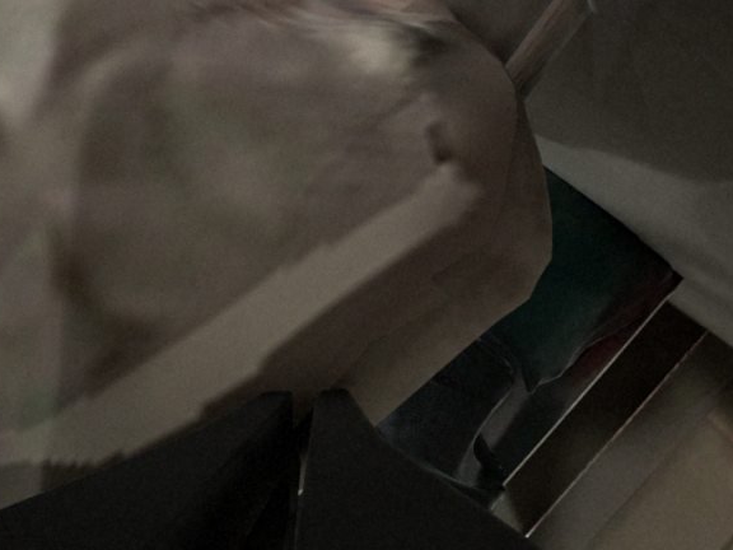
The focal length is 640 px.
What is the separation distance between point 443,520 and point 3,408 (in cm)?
9.0

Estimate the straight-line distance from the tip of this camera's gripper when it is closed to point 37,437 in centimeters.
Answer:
4.4

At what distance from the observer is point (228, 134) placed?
0.10m

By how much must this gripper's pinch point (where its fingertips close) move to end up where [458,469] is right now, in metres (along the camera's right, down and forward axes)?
(0.072, 0.112, 0.343)

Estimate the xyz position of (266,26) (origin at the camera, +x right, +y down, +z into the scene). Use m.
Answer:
(-0.017, -0.042, 0.110)

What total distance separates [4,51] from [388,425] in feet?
1.30

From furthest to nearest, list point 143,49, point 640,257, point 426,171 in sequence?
point 640,257 > point 143,49 > point 426,171

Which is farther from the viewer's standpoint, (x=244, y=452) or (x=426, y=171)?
(x=426, y=171)

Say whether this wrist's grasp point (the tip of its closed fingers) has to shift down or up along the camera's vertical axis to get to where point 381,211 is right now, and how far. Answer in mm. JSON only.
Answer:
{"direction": "up", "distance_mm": 31}

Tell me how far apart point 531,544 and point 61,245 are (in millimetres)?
92

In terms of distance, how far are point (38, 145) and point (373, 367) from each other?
69 mm

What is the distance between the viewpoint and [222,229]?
0.317 ft

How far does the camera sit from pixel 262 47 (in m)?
0.11

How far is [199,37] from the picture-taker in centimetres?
10.9

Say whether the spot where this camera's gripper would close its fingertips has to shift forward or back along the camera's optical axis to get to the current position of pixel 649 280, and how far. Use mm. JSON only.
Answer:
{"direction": "forward", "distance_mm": 339}

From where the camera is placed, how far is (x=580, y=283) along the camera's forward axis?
1.400 feet

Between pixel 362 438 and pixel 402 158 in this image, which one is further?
pixel 402 158

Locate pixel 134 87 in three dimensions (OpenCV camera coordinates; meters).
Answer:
(-0.039, -0.032, 0.108)

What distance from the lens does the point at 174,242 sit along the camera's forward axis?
99 mm

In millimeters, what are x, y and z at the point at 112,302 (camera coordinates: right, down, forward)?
(-40, 4, 101)

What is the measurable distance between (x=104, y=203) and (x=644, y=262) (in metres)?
0.40

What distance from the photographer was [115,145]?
0.11 metres

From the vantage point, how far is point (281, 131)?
0.10 metres

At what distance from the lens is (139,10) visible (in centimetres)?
11.2

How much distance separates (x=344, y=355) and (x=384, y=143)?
0.100 feet

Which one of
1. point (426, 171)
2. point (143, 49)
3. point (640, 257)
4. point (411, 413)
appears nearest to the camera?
point (426, 171)

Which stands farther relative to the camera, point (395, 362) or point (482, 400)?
point (482, 400)
